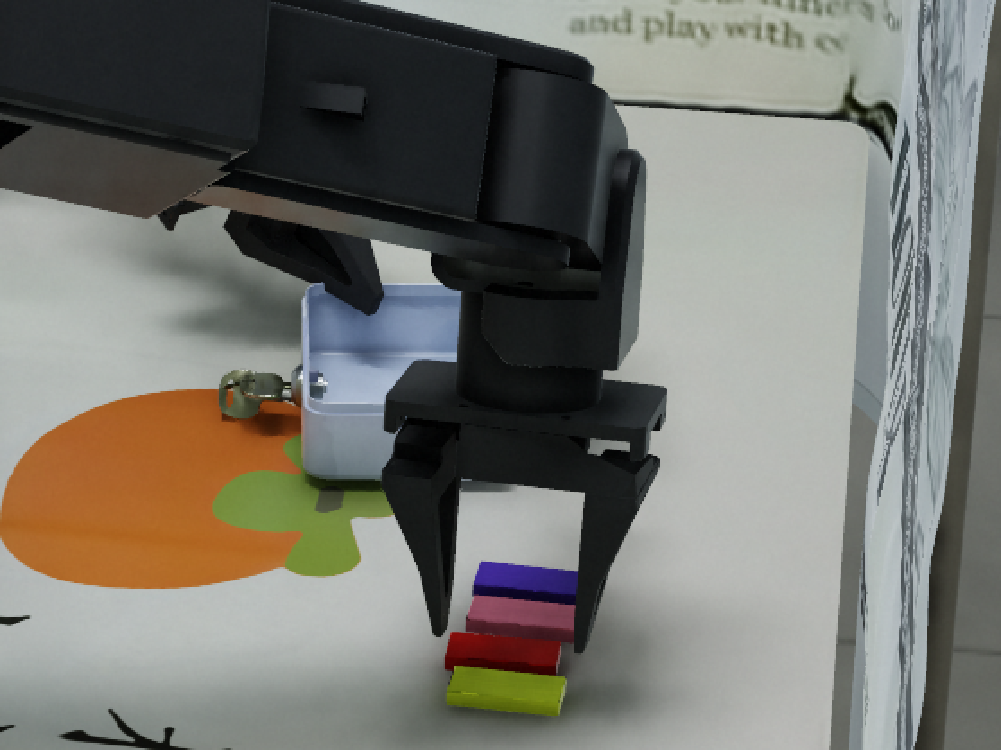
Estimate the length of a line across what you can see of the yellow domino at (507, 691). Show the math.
Real size ~ 4.5 cm
Edge pixels: (448, 685), (562, 697)
Size in the image = sqrt((562 - 448)**2 + (697 - 685)**2) = 115 px
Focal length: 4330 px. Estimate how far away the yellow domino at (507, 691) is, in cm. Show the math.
Distance = focal length * real size / size in the image = 4330 * 4.5 / 115 = 169.4 cm
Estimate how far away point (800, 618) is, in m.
1.775
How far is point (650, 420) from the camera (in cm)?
165.4
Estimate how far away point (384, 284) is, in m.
1.953
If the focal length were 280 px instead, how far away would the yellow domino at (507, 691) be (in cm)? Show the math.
Distance = focal length * real size / size in the image = 280 * 4.5 / 115 = 11.0 cm
